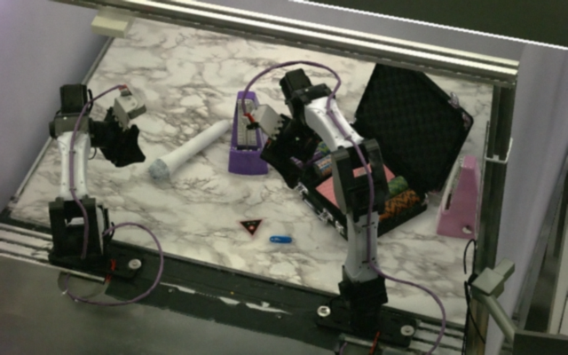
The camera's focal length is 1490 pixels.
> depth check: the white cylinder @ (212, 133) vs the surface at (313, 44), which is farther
white cylinder @ (212, 133)
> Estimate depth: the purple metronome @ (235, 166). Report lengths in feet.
11.1
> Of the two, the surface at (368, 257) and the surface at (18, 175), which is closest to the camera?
surface at (368, 257)
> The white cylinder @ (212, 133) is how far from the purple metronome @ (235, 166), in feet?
0.4
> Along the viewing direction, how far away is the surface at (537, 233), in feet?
10.6
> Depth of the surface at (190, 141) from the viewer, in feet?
11.2
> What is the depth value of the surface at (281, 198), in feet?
11.0
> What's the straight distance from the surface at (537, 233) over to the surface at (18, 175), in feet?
3.9
